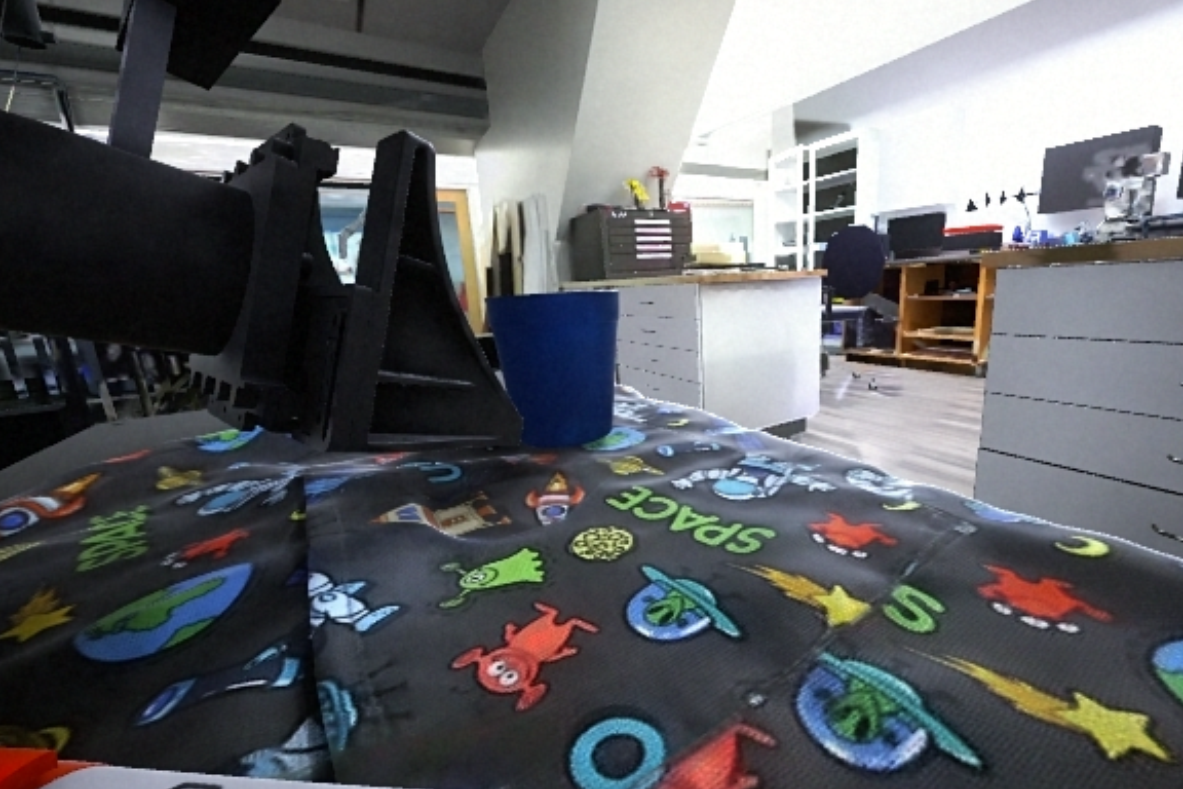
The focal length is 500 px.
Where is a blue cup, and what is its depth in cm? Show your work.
Location: (571, 385)
Endpoints: (552, 293), (558, 447)
Apparent size = √((558 − 552)² + (447 − 293)²) = 154 px
True size ≈ 8.3 cm
Distance = focal length × true size / apparent size = 500 × 8.3 / 154 = 26.9 cm
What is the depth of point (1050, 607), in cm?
12.8
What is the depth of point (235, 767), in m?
0.092
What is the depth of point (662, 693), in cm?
10.6
